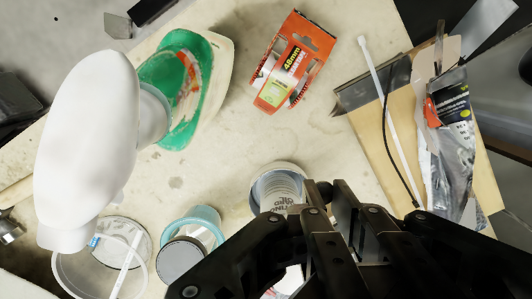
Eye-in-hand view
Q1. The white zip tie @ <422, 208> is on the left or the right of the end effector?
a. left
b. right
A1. b

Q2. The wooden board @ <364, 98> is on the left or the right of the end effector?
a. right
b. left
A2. a

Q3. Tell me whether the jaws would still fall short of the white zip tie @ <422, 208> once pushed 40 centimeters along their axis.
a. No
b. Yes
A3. a

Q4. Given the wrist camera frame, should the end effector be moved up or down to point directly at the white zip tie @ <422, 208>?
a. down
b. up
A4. a

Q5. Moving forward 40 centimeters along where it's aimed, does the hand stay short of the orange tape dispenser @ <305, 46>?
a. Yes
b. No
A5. b

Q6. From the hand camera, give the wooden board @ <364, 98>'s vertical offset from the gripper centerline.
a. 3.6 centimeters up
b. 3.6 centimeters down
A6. a

